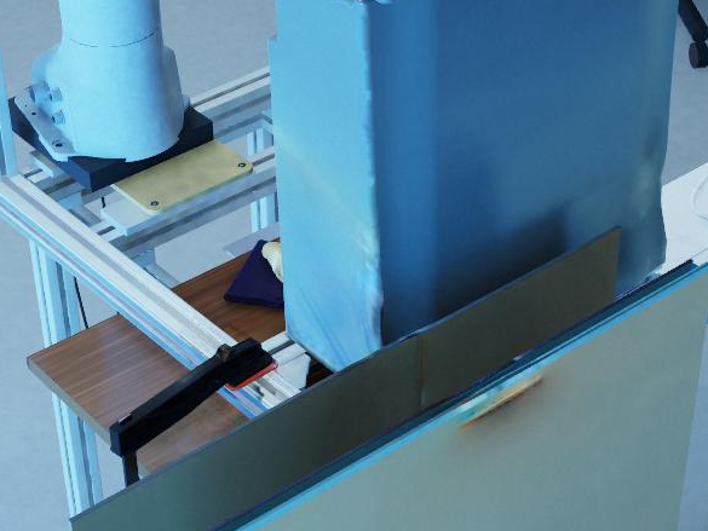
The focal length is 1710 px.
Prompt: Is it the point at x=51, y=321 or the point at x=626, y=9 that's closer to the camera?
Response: The point at x=626, y=9.

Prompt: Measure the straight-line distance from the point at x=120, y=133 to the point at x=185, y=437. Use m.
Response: About 0.41 m.

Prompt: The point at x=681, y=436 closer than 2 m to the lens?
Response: Yes.

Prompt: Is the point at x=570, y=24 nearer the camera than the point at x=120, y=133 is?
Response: Yes.

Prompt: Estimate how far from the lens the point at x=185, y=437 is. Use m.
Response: About 1.67 m.

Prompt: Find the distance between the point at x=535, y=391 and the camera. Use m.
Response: About 1.48 m.

